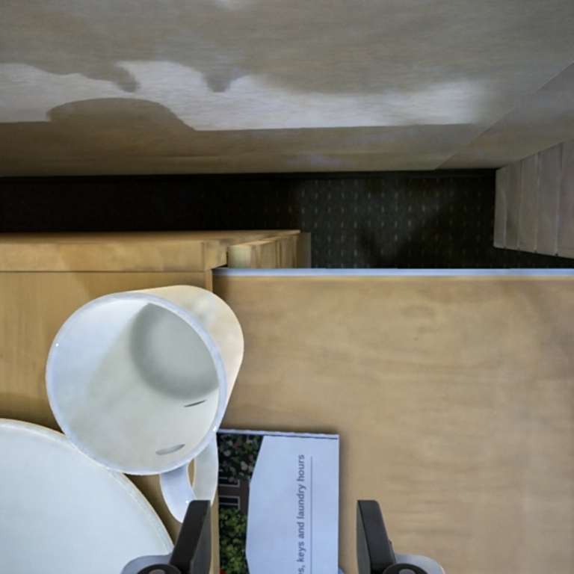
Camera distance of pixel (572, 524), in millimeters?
391 millimeters
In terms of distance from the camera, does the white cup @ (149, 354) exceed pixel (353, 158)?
no
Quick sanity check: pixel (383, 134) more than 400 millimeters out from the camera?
yes
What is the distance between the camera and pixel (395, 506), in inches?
16.0 inches
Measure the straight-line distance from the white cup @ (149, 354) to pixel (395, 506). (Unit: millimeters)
208 millimeters
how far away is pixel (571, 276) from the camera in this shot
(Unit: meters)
0.373 meters
